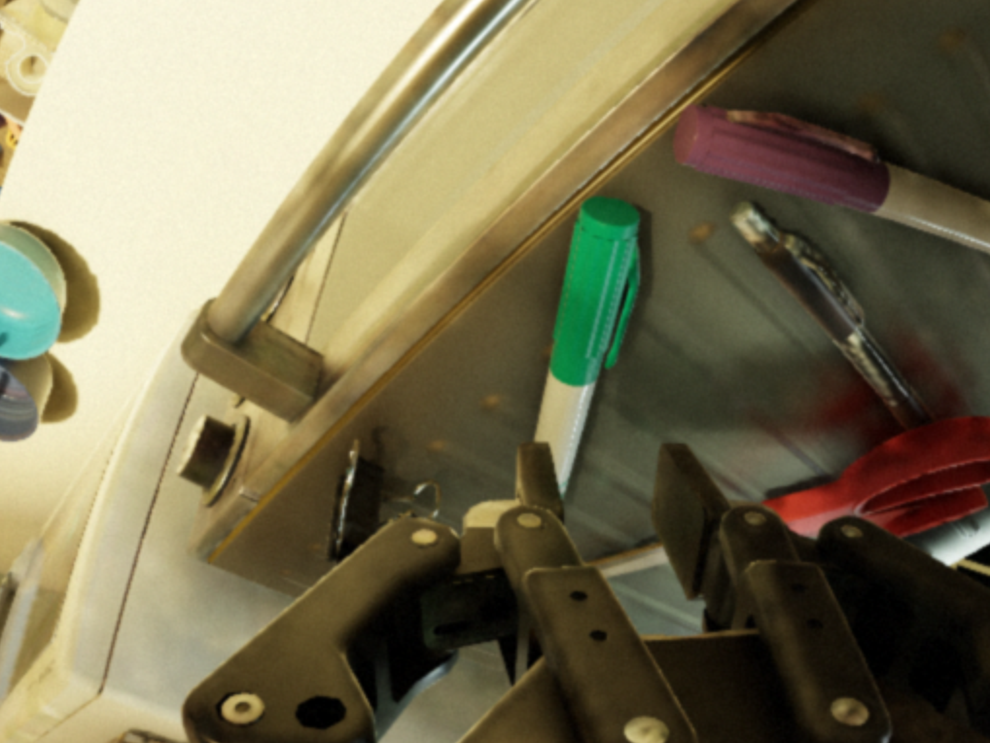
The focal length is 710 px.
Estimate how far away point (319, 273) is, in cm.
32.5
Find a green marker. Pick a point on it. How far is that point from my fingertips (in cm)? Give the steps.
Where the fingertips would meet: pixel (598, 479), depth: about 17.2 cm
Green marker: pixel (600, 242), depth: about 16.4 cm
Forward = object depth - fingertip depth = 16.4 - 17.2 = -0.8 cm
Right of the fingertips: about 0.0 cm
Down from the fingertips: about -5.7 cm
Total distance = sqrt(forward^2 + right^2 + down^2) = sqrt((-0.8)^2 + 0.0^2 + (-5.7)^2) = 5.8 cm
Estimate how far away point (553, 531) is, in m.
0.120
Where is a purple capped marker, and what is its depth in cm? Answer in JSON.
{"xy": [763, 142], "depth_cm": 14.4}
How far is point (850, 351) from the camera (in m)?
0.194
